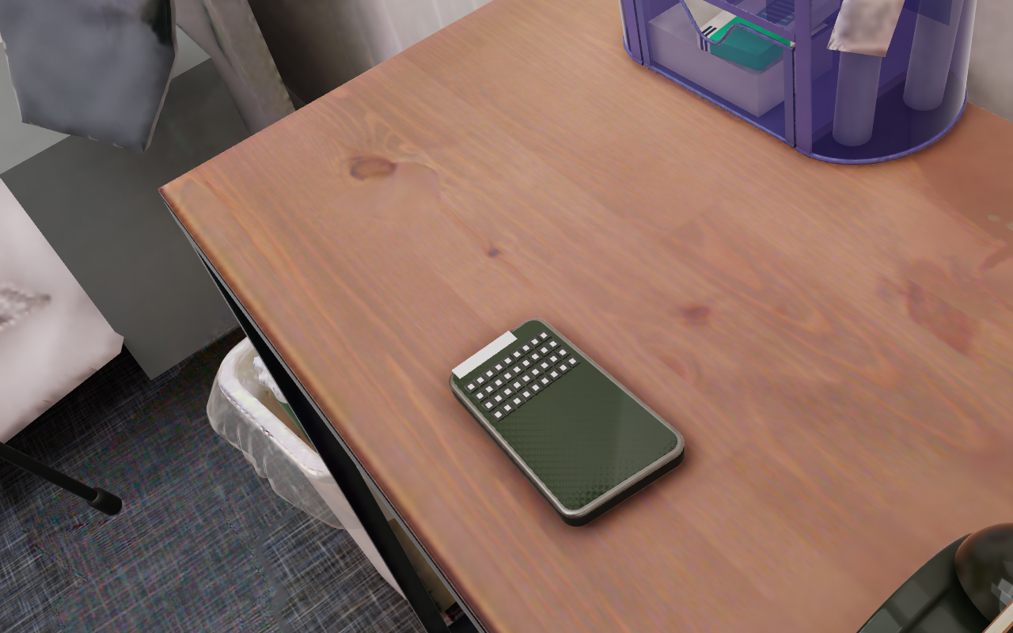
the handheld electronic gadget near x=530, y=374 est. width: 59 millimeters.
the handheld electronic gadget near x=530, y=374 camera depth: 464 millimeters.
